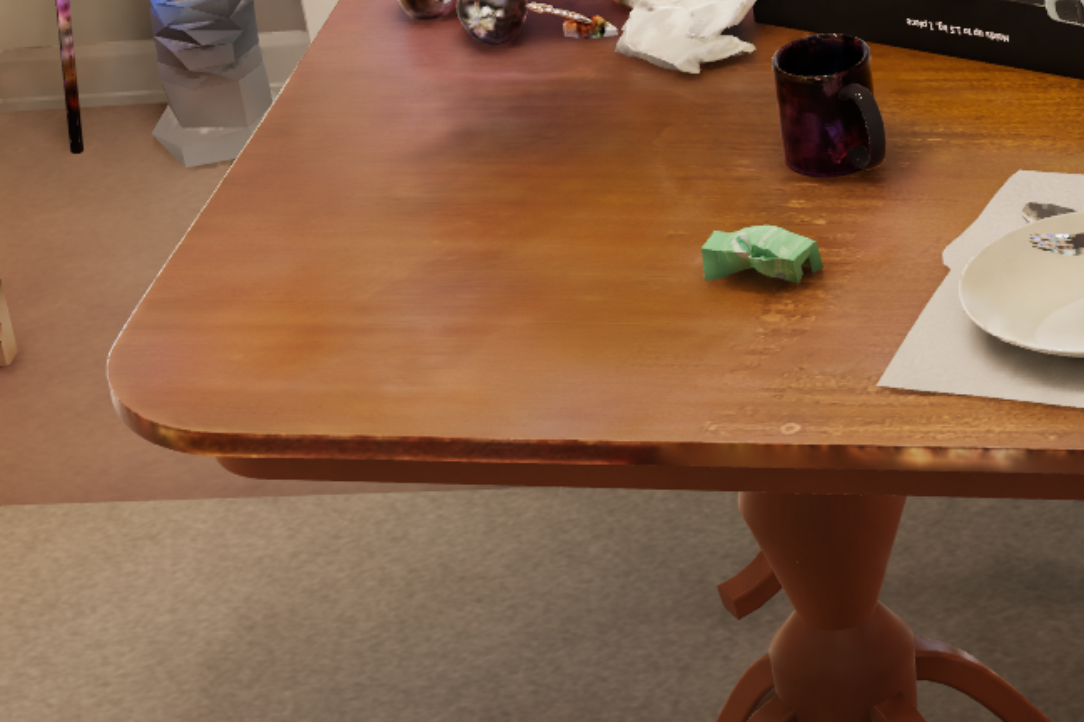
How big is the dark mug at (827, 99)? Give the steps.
True span: about 12.3 cm
Opposite edges: (819, 35), (838, 176)
Span in pixels = sqrt((838 - 819)^2 + (176 - 35)^2) = 142 px
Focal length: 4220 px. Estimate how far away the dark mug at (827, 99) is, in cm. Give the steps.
Depth = focal length * true span / span in pixels = 4220 * 12.3 / 142 = 365.5 cm
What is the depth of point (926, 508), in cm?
452.8
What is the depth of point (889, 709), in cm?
371.5
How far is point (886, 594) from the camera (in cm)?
439.3
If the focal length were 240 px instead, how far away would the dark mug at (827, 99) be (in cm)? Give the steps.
Depth = focal length * true span / span in pixels = 240 * 12.3 / 142 = 20.8 cm
